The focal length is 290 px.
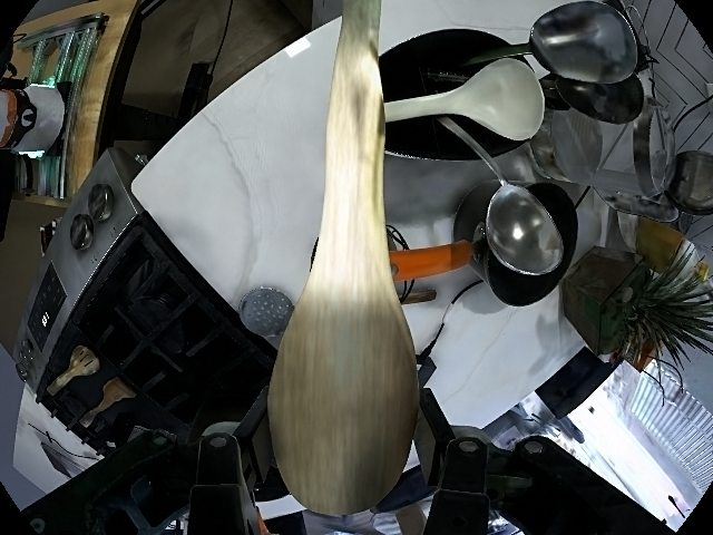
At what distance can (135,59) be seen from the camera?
80.6cm

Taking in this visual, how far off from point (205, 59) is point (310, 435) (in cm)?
143.0

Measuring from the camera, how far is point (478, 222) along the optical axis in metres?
0.33

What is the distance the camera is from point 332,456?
9.0 centimetres

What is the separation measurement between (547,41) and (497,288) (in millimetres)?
319

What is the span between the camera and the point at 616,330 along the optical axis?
0.37m

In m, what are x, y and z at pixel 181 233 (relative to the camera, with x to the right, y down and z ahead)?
(-0.242, -0.047, 0.342)

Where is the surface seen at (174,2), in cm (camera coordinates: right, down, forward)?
(-86.2, -125.2, 73.1)

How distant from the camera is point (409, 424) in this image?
0.301ft

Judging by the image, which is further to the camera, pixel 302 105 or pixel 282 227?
pixel 282 227

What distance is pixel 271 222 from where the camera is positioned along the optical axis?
1.185ft

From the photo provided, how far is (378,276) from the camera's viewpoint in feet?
0.33

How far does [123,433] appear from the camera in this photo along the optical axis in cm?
38.0

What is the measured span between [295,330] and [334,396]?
0.03 metres

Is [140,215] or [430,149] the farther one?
[140,215]

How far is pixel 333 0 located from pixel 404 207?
0.62 metres
